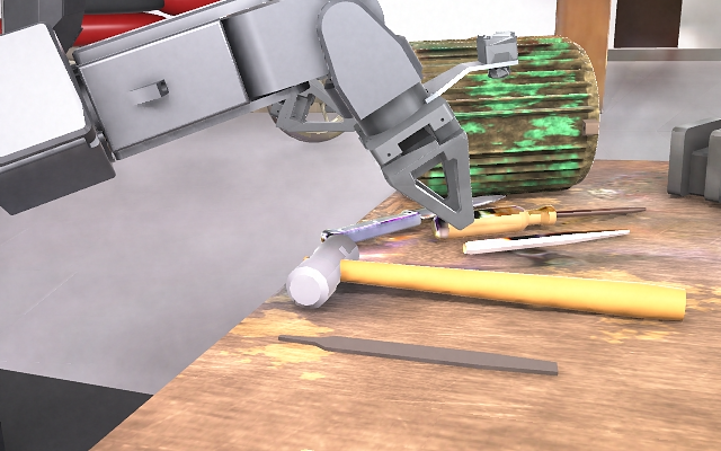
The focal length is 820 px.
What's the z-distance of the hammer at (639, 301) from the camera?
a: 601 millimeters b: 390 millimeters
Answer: a
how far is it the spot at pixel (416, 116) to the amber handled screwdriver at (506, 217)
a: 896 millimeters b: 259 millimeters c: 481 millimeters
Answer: b
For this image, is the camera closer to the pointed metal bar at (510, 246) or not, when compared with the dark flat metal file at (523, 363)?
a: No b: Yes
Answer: a
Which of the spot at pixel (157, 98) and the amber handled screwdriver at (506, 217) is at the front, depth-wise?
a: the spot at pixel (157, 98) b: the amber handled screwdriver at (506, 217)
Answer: a
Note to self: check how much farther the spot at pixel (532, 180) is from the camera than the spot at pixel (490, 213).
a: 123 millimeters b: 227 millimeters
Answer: a
